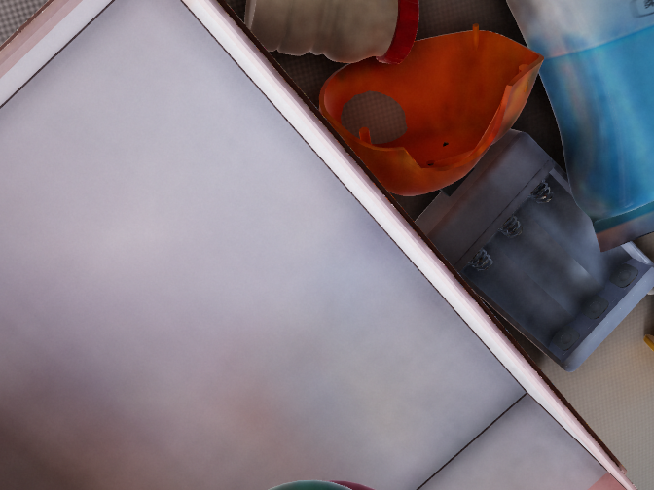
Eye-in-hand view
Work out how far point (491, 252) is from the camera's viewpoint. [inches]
9 inches
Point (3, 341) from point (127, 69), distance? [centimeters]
9 centimeters
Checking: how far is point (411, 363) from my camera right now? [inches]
10 inches
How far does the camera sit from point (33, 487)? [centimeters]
22 centimeters
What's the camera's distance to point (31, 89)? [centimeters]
19 centimeters
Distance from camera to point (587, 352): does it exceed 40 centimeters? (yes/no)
No
